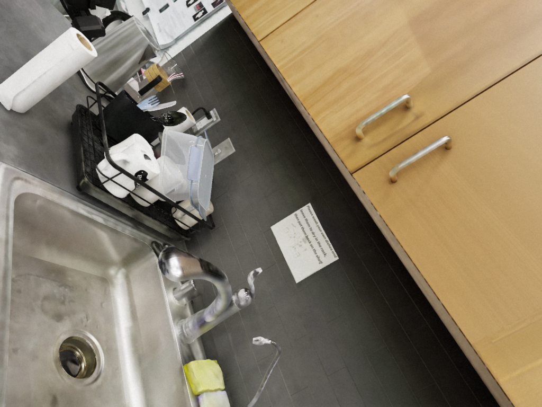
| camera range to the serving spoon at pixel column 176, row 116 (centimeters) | 101 |
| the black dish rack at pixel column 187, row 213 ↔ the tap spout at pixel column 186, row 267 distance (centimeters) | 35 |
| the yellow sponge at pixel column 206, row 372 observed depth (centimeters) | 77 |
